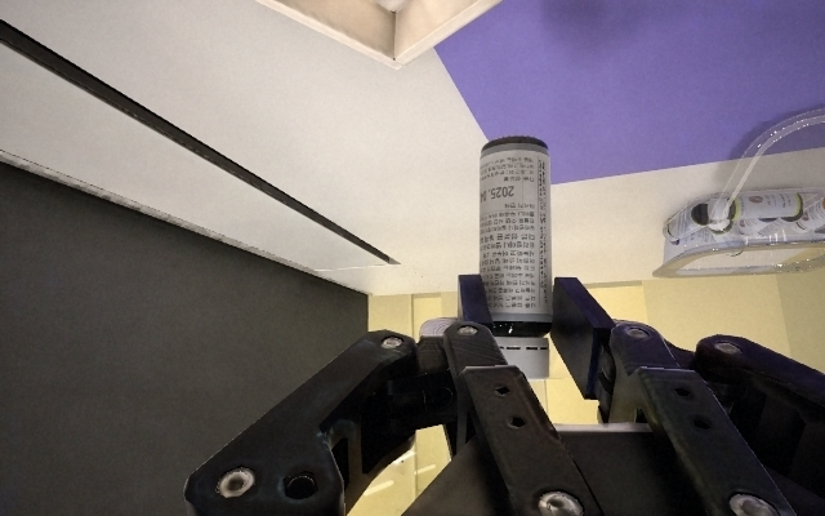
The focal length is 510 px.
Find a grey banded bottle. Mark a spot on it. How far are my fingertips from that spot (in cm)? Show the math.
Where the fingertips would meet: pixel (515, 303), depth ≈ 16.8 cm
Grey banded bottle: pixel (505, 249), depth ≈ 16.0 cm
Forward = object depth - fingertip depth = 16.0 - 16.8 = -0.8 cm
Right of the fingertips ≈ -0.5 cm
Down from the fingertips ≈ -1.8 cm
Distance = √(forward² + right² + down²) = √((-0.8)² + (-0.5)² + (-1.8)²) = 2.0 cm
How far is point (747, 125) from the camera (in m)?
0.37
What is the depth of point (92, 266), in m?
0.49
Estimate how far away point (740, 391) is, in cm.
11.3
